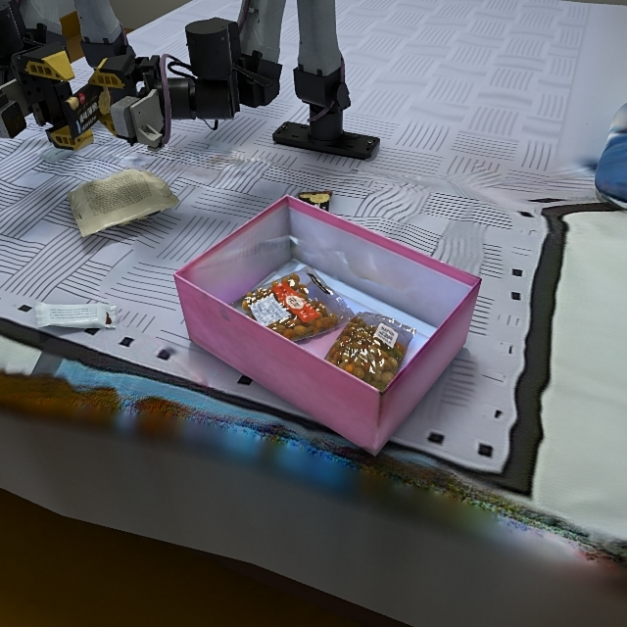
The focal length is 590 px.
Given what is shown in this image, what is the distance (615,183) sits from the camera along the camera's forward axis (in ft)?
3.104

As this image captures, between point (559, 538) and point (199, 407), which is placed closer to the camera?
point (559, 538)

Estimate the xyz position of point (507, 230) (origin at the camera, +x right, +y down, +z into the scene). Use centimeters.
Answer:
(30.4, -12.9, 92.3)

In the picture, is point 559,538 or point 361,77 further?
point 361,77

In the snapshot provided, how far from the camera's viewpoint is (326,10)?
3.060ft

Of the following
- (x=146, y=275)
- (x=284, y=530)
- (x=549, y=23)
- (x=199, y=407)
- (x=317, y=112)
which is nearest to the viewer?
(x=199, y=407)

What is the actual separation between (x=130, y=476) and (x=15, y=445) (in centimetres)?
16.8

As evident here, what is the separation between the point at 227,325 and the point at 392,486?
0.246m

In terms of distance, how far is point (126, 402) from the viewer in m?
0.691

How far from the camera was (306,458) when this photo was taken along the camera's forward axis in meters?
0.637

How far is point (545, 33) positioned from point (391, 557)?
1.495 metres

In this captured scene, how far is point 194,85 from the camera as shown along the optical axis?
838mm

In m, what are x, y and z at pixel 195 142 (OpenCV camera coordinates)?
(-0.229, -0.331, 1.145)

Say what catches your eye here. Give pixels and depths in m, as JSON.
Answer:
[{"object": "beige snack packet", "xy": [123, 206], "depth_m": 0.918}, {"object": "pink box", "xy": [290, 374], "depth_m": 0.632}, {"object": "black cracker pack", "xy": [81, 113], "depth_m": 0.818}, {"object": "white snack bar", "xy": [82, 318], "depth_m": 0.762}]

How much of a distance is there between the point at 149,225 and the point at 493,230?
54.2 cm

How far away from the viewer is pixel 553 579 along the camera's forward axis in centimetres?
58.5

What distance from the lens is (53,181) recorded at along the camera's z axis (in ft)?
3.371

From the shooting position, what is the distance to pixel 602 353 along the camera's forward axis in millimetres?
726
